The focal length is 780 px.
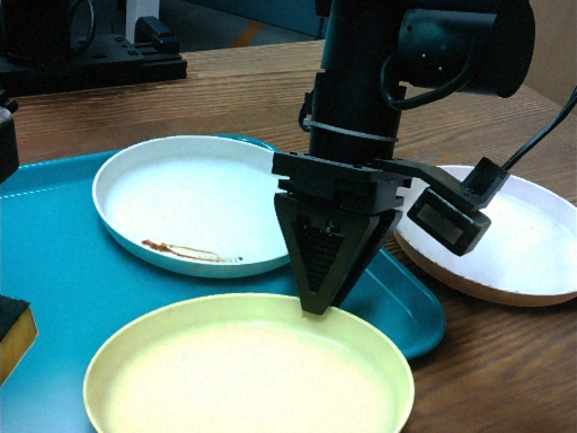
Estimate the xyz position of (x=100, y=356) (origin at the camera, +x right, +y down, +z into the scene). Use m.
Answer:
(-0.110, 0.082, 0.455)

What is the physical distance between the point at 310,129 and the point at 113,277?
17.5 cm

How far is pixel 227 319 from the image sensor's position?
0.522 meters

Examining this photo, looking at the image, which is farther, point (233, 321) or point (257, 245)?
point (257, 245)

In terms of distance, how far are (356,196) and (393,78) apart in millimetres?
80

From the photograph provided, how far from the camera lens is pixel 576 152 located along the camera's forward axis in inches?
32.89

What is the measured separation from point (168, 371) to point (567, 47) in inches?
26.18

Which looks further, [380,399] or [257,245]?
[257,245]

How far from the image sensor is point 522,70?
17.80 inches

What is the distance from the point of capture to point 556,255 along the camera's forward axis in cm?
65.5

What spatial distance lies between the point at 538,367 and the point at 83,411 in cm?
30.7

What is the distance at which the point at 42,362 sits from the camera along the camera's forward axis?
47.4 centimetres

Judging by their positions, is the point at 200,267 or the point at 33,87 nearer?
the point at 200,267

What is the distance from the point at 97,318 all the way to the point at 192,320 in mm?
62

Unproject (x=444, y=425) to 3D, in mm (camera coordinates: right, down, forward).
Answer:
(97, 130, 484)

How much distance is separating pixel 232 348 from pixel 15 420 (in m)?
0.136

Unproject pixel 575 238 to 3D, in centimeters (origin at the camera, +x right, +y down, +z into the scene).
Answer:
(25.0, 1.9, 67.8)

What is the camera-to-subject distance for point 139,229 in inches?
23.37

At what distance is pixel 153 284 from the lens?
54.9 centimetres

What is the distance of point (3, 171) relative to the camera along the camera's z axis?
0.935 feet

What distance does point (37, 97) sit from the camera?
76.0cm

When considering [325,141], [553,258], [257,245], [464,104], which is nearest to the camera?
[325,141]

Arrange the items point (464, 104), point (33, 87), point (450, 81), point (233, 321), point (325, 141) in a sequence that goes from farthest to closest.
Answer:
point (464, 104), point (33, 87), point (233, 321), point (325, 141), point (450, 81)
